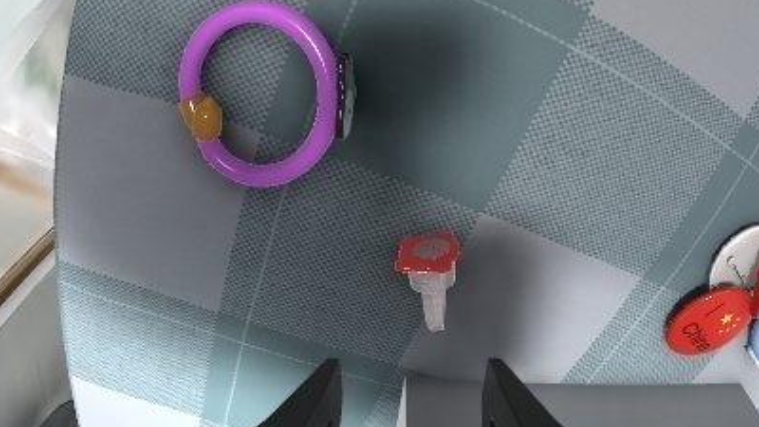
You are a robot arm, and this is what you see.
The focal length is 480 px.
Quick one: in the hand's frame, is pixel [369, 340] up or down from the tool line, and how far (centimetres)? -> Down: 4.3 centimetres.
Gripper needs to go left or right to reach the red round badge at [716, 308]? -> Right.
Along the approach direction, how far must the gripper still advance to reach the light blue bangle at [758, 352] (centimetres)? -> Approximately 6.6 centimetres.
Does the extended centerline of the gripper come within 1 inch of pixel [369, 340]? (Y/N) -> N.
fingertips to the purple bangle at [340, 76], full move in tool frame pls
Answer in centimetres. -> Left: 2.0 centimetres; up: 6.3 centimetres; forward: 4.5 centimetres.
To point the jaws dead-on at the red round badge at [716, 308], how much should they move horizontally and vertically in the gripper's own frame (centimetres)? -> Right: 12.5 centimetres; down: 2.4 centimetres.
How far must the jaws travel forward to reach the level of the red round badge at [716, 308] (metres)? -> Approximately 0.059 metres.
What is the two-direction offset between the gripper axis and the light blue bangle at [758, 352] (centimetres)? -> Right: 17.0 centimetres; down: 5.7 centimetres.
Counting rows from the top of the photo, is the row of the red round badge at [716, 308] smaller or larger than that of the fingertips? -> Smaller.
